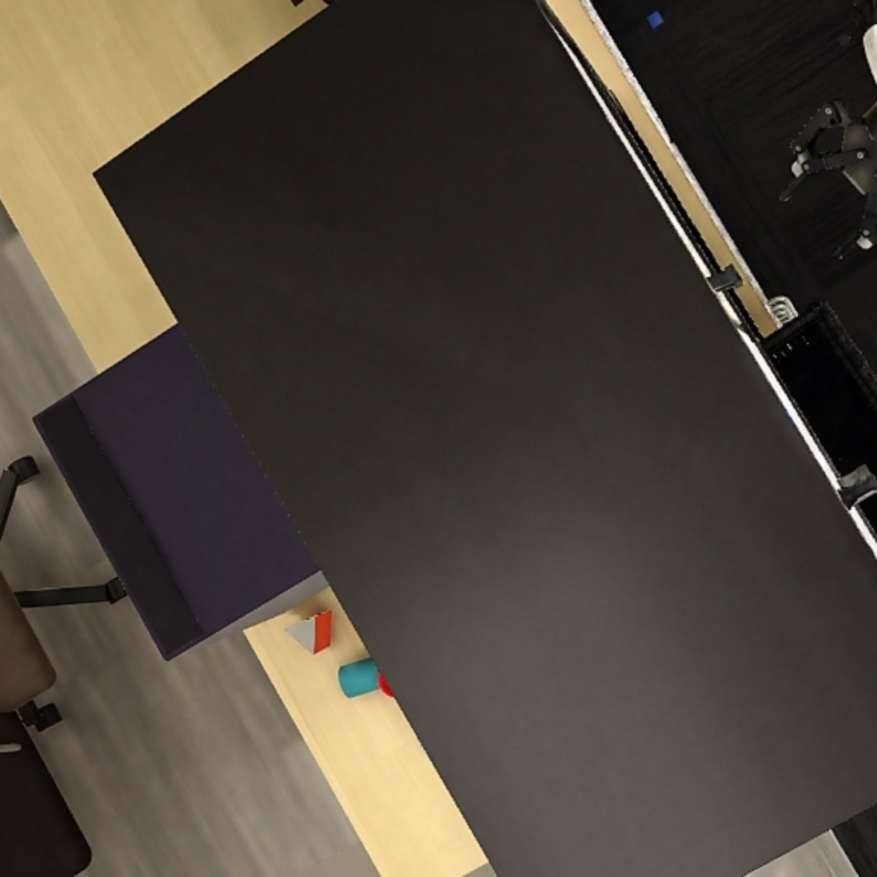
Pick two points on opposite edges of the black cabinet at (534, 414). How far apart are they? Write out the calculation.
Real size ≈ 76.3 cm
Endpoints: (307, 20), (787, 852)
Size in pixels = sqrt((787 - 307)^2 + (852 - 20)^2) = 961 px
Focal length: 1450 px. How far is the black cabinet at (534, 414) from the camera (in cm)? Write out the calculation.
Distance = focal length * real size / size in pixels = 1450 * 76.3 / 961 = 115.1 cm
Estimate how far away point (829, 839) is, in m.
2.730
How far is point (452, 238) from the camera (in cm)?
115.7
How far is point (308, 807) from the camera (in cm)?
293.4
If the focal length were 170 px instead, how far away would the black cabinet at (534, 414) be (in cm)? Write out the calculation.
Distance = focal length * real size / size in pixels = 170 * 76.3 / 961 = 13.5 cm
